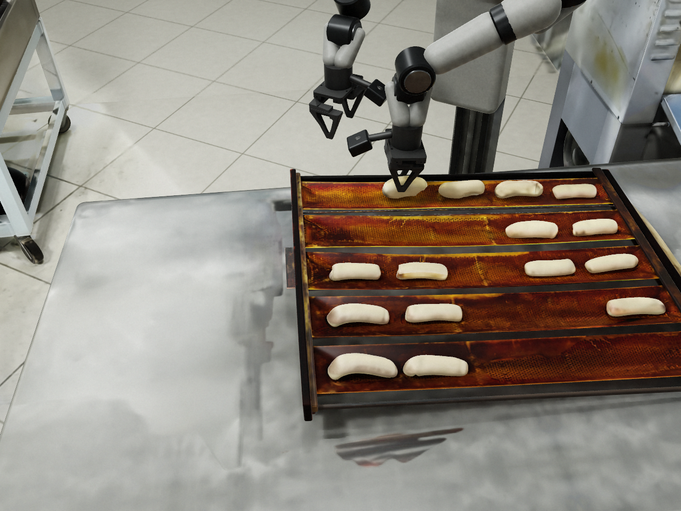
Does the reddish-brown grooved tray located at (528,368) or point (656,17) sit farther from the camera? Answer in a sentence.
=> I'd go with point (656,17).
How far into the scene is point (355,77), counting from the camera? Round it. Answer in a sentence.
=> The camera is 1.3 meters from point (355,77).
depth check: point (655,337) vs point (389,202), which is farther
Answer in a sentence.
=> That's point (389,202).
